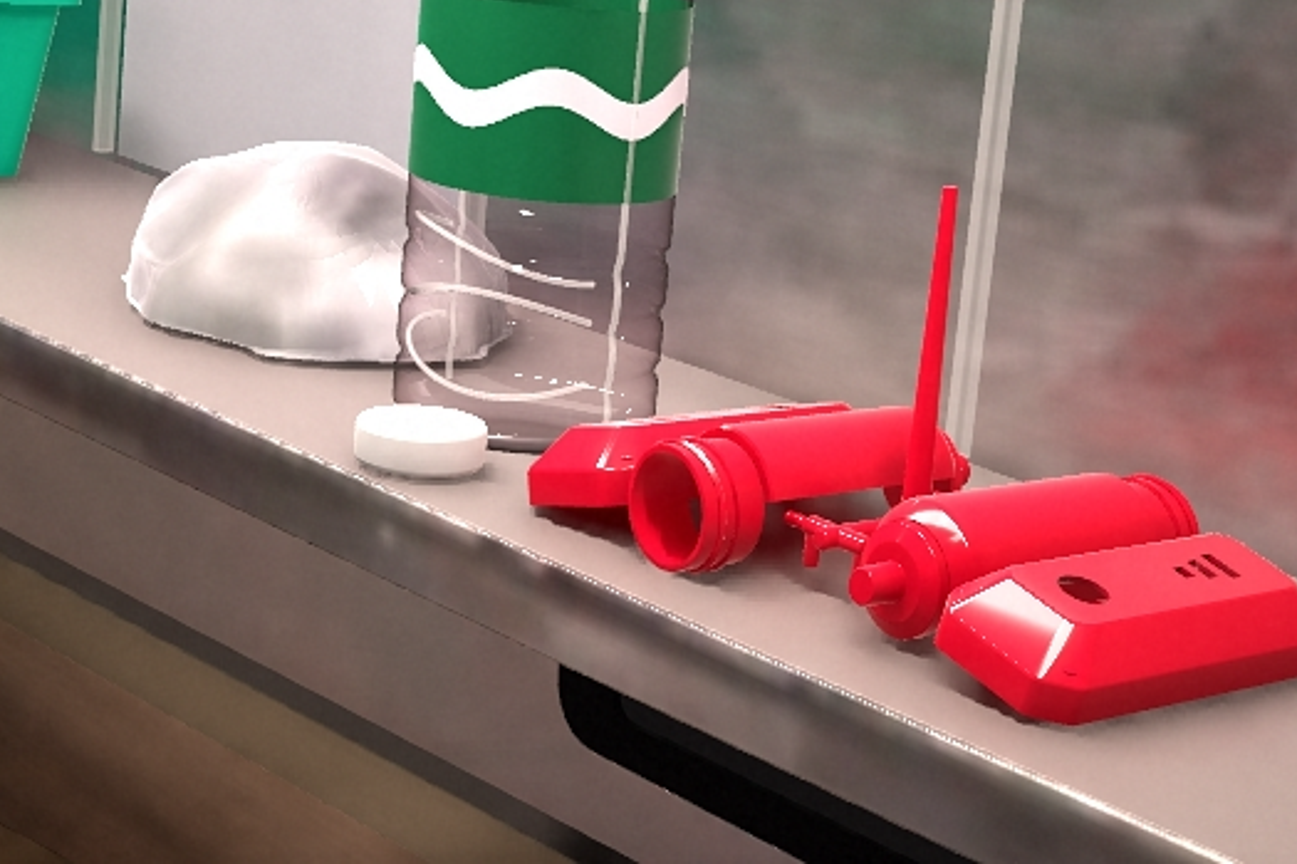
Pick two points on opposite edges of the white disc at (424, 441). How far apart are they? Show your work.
True size ~ 3.2 cm
Opposite edges: (354, 441), (487, 441)
Size in the image = 487 - 354 = 133 px
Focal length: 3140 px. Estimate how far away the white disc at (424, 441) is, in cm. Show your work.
Depth = focal length * true size / size in the image = 3140 * 3.2 / 133 = 75.5 cm
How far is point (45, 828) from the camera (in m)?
1.227
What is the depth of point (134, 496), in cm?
124.0
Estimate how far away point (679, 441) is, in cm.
69.9
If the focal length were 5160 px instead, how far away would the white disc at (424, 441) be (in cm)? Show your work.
Depth = focal length * true size / size in the image = 5160 * 3.2 / 133 = 124.2 cm
